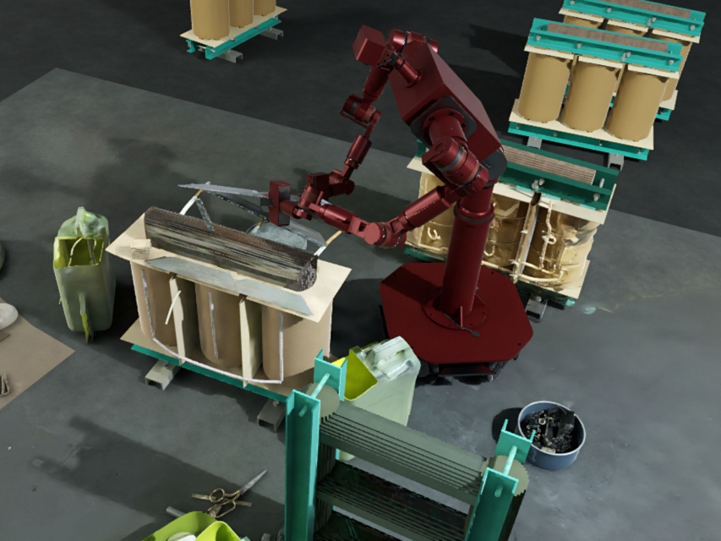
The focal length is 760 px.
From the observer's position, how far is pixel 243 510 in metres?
2.522

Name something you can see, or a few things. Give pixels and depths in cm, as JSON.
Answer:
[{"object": "green plastic jerrycan", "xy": [74, 275], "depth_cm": 287.2}]

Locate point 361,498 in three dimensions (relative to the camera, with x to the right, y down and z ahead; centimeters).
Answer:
(0.2, 62.3, 208.4)

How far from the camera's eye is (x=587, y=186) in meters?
2.960

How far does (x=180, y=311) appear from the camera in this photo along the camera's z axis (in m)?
2.661

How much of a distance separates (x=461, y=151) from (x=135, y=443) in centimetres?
155.9

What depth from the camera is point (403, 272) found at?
313.9 centimetres

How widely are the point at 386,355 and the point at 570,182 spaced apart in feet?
3.474

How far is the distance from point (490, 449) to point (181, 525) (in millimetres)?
1123

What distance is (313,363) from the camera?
267.5 centimetres

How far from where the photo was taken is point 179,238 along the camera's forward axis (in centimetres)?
257.5

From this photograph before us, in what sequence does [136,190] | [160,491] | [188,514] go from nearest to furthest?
[188,514]
[160,491]
[136,190]

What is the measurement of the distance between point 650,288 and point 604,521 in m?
1.334

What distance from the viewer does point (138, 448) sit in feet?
8.794

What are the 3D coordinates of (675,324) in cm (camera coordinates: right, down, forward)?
(139.5, 23.7, 337.2)

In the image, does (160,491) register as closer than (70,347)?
Yes

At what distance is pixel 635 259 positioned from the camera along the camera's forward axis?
3711mm

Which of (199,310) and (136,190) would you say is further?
(136,190)
